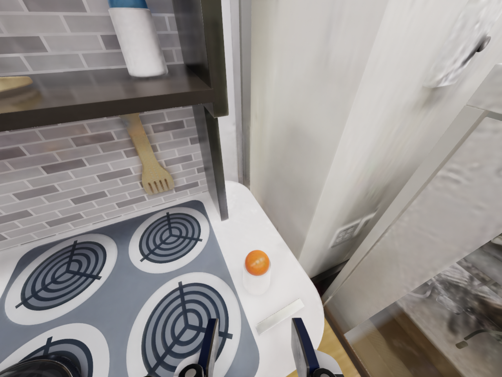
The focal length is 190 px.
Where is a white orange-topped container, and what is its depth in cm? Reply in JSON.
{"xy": [258, 264], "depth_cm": 19.6}
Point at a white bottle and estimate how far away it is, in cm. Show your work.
Location: (141, 63)
Edge pixels: (119, 43), (156, 30)
Size in the image = sqrt((156 - 119)**2 + (43 - 30)**2) = 39 px
Physical size ~ 3.2 cm
Distance from the camera = focal length * physical size / size in the image = 190 * 3.2 / 39 = 15.6 cm
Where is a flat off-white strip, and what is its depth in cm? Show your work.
Location: (290, 308)
Edge pixels: (256, 330), (302, 302)
Size in the image = sqrt((302 - 256)**2 + (330 - 302)**2) = 54 px
Physical size ~ 6.0 cm
Distance from the camera = focal length * physical size / size in the image = 190 * 6.0 / 54 = 21.1 cm
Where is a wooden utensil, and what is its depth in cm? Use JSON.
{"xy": [158, 183], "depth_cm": 30.4}
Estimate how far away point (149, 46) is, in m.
0.16
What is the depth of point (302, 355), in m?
0.10
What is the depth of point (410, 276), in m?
0.44
